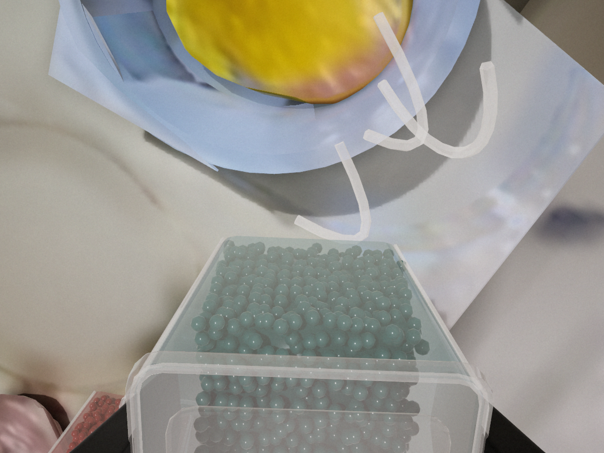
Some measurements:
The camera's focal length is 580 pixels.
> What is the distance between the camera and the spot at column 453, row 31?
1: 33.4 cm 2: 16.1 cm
2
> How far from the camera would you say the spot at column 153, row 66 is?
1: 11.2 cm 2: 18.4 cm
2
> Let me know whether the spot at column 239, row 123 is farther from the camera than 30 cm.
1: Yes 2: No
2
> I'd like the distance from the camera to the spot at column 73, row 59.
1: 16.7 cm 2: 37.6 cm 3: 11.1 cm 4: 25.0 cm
1
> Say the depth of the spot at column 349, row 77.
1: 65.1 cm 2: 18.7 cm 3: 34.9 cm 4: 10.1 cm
2
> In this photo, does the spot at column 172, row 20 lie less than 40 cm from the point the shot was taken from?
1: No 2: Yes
2
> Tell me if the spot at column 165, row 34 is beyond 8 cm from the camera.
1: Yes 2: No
1
